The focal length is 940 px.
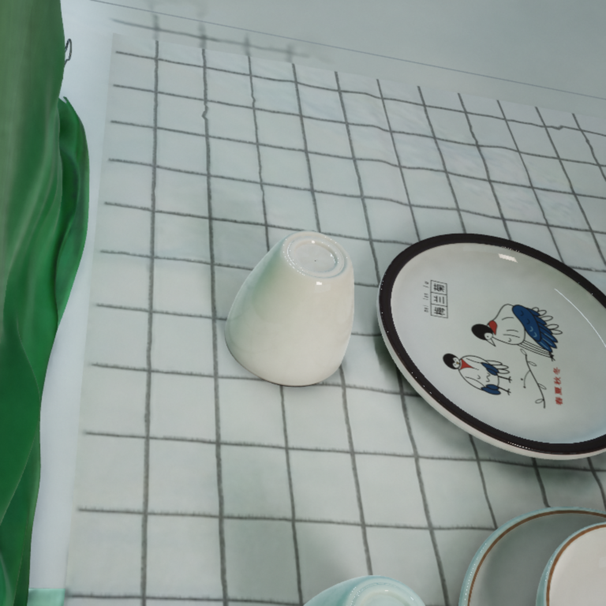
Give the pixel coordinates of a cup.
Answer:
(307, 324)

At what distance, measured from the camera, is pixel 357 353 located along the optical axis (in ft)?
1.959

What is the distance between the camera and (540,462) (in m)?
0.574

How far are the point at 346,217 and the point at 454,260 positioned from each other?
8.5cm

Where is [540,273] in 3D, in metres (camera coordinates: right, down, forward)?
(0.171, -0.021, 0.678)

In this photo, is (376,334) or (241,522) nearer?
(241,522)

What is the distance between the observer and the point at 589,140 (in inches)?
33.80

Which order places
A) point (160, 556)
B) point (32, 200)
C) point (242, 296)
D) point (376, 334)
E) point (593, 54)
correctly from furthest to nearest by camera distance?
point (593, 54), point (376, 334), point (242, 296), point (32, 200), point (160, 556)

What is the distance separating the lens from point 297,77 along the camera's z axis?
0.802 metres

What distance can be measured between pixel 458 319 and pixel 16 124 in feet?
1.054

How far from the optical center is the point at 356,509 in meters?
0.515

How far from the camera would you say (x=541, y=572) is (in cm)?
50.9

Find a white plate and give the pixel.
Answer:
(537, 320)

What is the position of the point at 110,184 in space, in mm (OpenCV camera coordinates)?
(-132, -81, 645)

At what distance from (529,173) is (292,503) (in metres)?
0.412

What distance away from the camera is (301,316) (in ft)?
1.740

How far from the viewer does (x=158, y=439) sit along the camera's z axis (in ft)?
1.682

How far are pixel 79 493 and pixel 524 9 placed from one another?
76.9 cm

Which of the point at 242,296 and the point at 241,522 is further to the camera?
the point at 242,296
